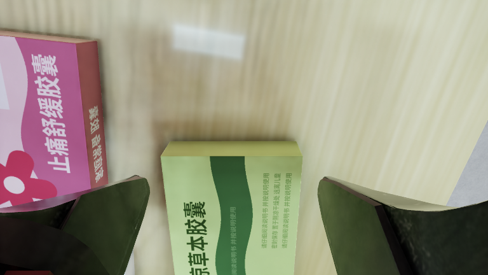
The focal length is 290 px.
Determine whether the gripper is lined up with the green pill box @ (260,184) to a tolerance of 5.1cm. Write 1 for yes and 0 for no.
1

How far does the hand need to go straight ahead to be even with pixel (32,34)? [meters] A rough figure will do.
0.05m

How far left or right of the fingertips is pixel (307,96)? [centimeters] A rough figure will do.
right by 4cm

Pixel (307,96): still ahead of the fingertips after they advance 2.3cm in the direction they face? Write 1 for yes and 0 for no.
1

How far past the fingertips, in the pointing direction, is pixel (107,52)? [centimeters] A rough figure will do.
5cm

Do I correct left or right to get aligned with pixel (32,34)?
left

